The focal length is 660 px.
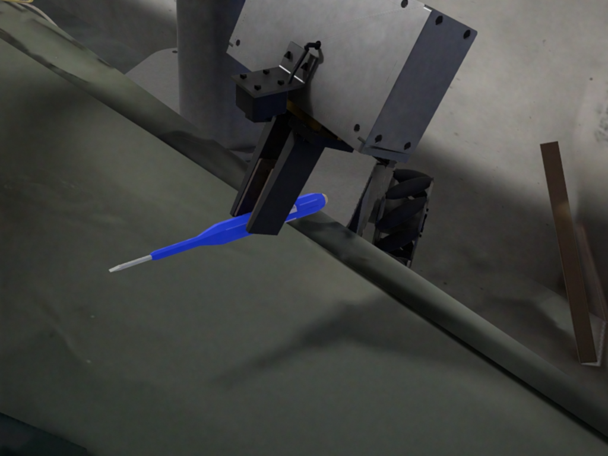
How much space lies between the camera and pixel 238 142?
0.990m

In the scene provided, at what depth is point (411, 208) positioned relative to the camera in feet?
3.780

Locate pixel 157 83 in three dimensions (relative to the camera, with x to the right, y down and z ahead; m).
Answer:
(-0.260, -0.257, 1.169)

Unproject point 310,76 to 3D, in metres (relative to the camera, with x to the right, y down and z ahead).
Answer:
(0.004, -0.090, 0.388)

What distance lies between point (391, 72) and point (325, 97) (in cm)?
4.8

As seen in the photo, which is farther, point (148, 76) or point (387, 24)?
point (148, 76)

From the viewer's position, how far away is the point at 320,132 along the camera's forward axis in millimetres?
398

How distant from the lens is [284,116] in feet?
1.390

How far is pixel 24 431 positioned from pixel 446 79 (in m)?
0.302

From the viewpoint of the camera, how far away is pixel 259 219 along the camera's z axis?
0.431 m

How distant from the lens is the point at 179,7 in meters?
0.906

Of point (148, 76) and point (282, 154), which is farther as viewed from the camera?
point (148, 76)

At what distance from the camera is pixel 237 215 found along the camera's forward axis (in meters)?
0.445

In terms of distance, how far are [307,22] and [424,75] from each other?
85 millimetres

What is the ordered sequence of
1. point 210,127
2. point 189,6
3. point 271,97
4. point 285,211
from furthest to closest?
point 210,127, point 189,6, point 285,211, point 271,97

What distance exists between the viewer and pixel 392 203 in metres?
1.217

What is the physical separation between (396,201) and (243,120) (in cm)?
37.7

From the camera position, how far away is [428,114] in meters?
0.373

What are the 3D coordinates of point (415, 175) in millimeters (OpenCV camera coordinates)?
(206, -97, 1217)

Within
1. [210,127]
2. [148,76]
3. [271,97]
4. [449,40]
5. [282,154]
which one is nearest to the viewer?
[449,40]

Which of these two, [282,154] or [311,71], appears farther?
[282,154]

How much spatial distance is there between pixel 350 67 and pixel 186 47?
61.1 cm

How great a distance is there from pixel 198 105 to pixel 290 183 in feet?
1.888
